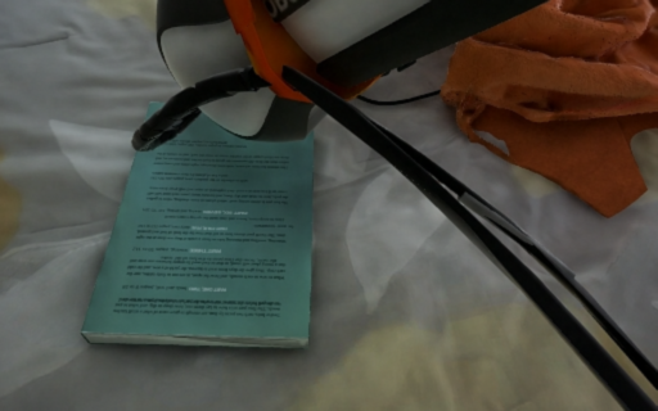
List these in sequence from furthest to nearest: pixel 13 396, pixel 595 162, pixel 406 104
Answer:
pixel 406 104 > pixel 595 162 > pixel 13 396

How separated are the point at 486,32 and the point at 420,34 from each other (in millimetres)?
386

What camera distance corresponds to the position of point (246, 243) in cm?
42.8

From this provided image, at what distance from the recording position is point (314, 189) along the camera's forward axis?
0.495 m

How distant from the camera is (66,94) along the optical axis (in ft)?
1.844

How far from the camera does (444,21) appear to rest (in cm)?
14.3

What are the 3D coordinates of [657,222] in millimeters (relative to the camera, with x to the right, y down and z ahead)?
(297, 16, 491)

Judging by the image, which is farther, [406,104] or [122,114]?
[406,104]

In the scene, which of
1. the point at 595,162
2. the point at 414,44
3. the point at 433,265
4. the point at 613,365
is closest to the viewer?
the point at 613,365

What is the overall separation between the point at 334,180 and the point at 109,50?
0.307 meters

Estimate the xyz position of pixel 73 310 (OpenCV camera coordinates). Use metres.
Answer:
(-0.195, 0.080, 0.415)

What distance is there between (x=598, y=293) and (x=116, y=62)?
0.526 metres

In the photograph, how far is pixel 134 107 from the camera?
555mm

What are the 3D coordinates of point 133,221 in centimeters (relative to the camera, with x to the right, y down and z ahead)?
(-15.8, 1.3, 43.7)

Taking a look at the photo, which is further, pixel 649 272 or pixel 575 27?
pixel 575 27

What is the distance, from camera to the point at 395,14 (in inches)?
6.01

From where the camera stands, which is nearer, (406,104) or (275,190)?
(275,190)

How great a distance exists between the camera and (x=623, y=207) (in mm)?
502

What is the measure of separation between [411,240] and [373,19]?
0.320 meters

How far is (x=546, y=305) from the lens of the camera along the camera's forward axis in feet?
0.444

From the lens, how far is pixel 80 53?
600 millimetres

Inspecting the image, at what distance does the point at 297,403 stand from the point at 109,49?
1.478 ft

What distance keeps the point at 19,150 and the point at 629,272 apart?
0.556 metres
